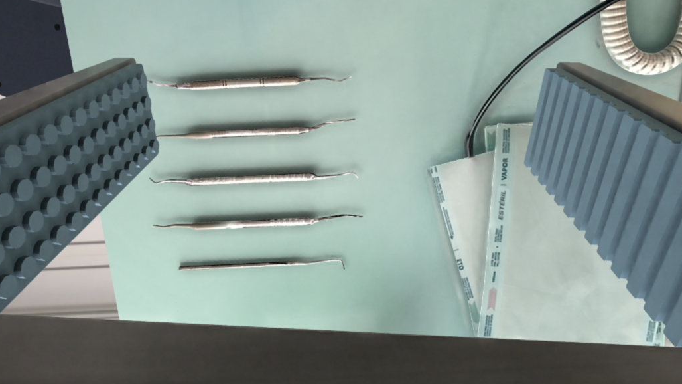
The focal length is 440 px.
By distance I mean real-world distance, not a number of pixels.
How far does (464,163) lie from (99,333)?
1.194 ft

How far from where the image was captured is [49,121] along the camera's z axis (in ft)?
0.21

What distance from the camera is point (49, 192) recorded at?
0.07 metres

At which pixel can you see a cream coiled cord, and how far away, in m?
[617, 34], 0.340 m

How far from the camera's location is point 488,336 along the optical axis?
387mm

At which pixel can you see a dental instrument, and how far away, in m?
[276,80], 0.344 m

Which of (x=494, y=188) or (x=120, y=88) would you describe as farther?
(x=494, y=188)

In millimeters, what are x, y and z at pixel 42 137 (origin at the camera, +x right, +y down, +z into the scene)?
(-45, -8, 63)

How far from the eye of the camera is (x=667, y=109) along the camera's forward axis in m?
0.07

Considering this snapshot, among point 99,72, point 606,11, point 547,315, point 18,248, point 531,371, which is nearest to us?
point 531,371

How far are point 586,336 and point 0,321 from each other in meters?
0.44

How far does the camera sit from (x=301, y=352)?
0.02m

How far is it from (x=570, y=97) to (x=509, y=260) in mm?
317

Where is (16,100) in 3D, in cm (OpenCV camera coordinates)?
(-5.1, -1.4, 6.6)

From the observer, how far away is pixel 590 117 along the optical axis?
7.5 centimetres

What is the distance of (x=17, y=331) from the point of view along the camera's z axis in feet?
0.08

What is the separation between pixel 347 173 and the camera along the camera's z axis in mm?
371

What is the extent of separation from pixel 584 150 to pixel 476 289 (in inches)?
13.14

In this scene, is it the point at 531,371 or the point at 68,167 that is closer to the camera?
the point at 531,371
